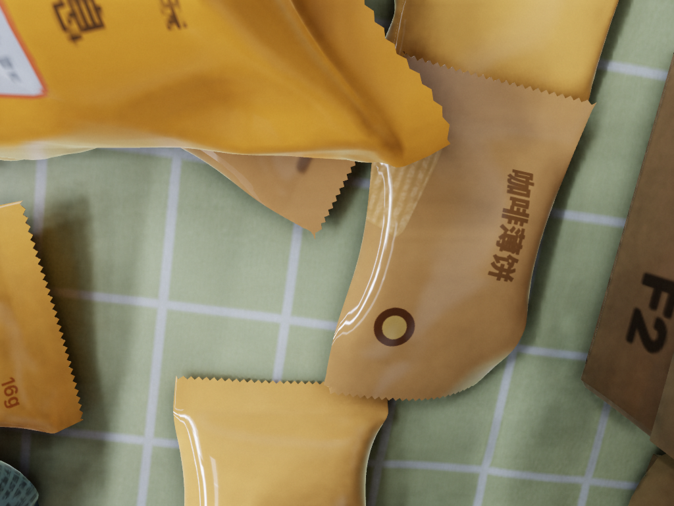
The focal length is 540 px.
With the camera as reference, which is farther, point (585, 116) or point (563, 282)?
point (563, 282)

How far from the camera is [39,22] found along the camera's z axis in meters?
0.073

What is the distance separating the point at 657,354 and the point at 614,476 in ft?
0.238

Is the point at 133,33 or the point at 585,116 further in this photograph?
the point at 585,116

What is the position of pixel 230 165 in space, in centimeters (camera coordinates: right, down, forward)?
(-3.1, -2.5, 15.4)

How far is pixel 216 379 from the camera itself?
0.178 meters

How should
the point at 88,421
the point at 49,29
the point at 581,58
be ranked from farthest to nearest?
the point at 88,421 > the point at 581,58 > the point at 49,29

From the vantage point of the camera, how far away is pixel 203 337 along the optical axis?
175 mm

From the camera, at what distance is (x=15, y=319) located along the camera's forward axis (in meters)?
0.154

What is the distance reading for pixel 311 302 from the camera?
176 millimetres

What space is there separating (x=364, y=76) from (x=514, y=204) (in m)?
0.073

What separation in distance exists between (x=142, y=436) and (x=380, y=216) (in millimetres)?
109

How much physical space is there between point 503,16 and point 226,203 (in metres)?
0.098

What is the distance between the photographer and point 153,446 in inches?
7.10

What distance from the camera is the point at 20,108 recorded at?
83 mm

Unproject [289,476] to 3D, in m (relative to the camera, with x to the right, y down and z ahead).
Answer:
(-0.015, 0.069, 0.166)

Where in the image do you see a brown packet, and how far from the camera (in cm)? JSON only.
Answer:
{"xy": [443, 267], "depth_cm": 15.5}

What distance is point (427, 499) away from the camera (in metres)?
0.193
